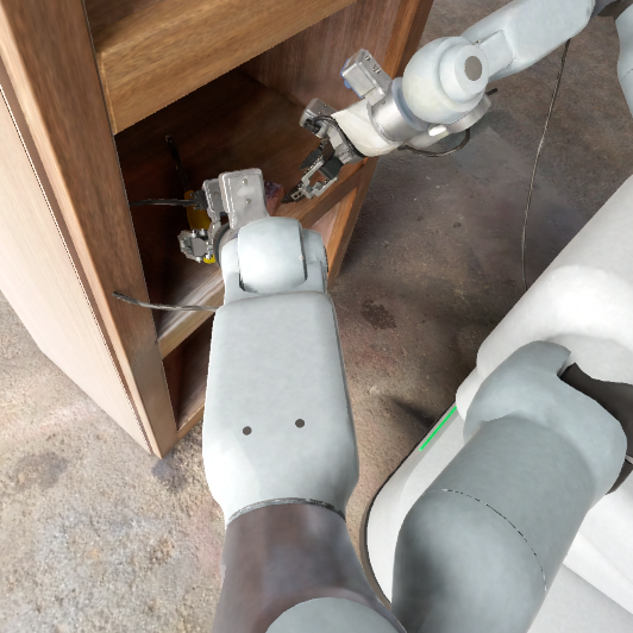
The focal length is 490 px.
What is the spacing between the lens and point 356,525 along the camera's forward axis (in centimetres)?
106.8

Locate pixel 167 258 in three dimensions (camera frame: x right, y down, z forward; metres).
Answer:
(-0.236, -0.092, 0.767)

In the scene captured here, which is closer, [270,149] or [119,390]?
[119,390]

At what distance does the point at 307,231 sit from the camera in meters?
0.451

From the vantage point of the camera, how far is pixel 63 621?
35.24 inches

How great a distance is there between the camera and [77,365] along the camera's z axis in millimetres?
914

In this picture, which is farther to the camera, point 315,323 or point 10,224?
point 10,224

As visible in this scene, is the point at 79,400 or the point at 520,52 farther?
the point at 79,400

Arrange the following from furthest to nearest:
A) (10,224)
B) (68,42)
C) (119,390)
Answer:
(119,390), (10,224), (68,42)

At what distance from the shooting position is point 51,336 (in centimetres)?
88.6

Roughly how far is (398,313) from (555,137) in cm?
112.6

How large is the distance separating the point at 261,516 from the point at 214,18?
0.387m

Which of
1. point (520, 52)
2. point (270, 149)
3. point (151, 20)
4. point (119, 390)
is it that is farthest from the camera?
point (270, 149)

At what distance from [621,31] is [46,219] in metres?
0.798

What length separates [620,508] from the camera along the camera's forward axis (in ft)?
2.262

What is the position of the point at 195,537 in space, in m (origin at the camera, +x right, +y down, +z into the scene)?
(-0.245, 0.446, 1.004)

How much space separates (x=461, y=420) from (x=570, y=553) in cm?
26.5

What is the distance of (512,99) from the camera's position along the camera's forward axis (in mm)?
2020

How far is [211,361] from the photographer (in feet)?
1.137

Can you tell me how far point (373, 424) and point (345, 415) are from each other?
3.005ft

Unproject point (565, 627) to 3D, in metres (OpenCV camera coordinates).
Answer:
(0.382, 0.477, 0.791)

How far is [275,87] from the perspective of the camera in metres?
1.032

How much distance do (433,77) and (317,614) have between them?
54.0 centimetres
